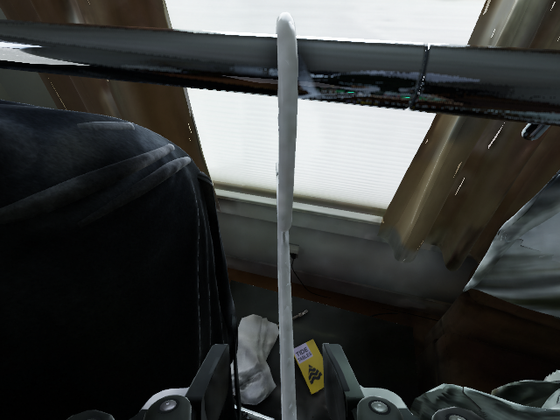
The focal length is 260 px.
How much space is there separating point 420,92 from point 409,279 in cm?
171.3

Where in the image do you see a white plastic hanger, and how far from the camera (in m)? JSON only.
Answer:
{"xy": [286, 180], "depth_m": 0.109}

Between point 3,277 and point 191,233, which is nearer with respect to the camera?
point 3,277

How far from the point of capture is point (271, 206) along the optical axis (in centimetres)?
135.1

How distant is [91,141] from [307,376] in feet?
3.640

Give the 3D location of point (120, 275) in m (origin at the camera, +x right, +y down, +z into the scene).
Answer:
(-0.158, 0.064, 0.259)

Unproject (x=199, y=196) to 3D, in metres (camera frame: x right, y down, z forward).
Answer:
(-0.124, -0.021, 0.407)

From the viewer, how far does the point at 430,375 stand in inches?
49.56

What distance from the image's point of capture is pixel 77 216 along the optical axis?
0.756 ft

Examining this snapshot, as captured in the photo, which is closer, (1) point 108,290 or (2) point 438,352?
(1) point 108,290

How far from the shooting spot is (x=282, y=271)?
150 mm

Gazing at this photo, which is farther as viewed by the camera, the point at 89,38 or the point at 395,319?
the point at 395,319

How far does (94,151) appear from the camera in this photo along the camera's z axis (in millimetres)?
251

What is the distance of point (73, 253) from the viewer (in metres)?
0.228

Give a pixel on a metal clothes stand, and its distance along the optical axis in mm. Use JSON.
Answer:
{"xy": [507, 90], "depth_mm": 84}

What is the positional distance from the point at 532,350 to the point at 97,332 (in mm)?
1605

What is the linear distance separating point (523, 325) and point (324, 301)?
3.292ft

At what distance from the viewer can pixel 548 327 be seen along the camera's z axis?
1086mm

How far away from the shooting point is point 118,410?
285 mm
